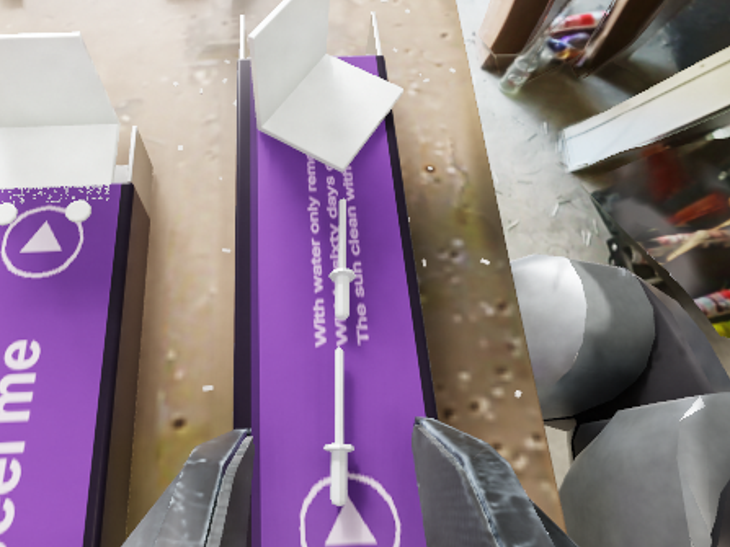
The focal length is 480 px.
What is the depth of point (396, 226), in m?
0.150
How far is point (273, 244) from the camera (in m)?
0.147
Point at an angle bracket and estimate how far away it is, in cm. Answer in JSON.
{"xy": [320, 111], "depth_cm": 16.5}
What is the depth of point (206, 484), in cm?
6.9
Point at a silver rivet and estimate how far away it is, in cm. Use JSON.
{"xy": [335, 275], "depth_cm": 13.8}
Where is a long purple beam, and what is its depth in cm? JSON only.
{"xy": [28, 387], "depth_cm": 13.0}
